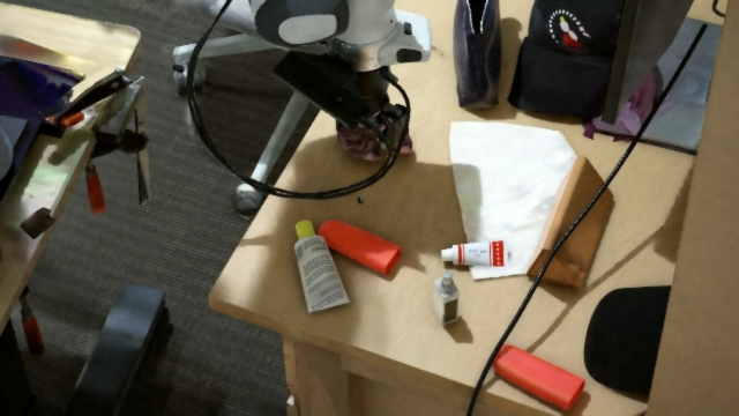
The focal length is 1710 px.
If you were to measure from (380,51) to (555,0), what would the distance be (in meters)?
0.374

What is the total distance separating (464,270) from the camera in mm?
2156

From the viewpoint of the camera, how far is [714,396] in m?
1.878

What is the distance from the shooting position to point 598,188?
219.7cm

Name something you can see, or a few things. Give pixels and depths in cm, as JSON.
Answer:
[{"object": "black cable", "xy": [698, 37], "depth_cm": 213.5}, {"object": "dark blue pouch", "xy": [479, 86], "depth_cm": 229.6}, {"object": "white tube", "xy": [311, 251], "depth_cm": 214.3}]

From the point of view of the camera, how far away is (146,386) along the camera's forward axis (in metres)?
2.972

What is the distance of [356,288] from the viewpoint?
7.023ft

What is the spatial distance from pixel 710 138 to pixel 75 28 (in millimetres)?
1192

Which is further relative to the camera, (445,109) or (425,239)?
(445,109)

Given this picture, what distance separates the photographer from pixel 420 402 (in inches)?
87.17

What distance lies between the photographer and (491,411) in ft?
6.788

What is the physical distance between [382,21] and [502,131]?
30.7cm

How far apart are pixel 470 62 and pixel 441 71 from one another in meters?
0.110

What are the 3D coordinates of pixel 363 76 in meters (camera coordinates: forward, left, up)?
(2.138, 0.008, 0.164)

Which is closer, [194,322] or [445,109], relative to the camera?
[445,109]

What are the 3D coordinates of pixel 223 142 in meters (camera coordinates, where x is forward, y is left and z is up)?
(3.338, 0.285, 0.127)

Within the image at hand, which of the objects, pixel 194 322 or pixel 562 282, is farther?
pixel 194 322

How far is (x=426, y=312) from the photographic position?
211.5 centimetres
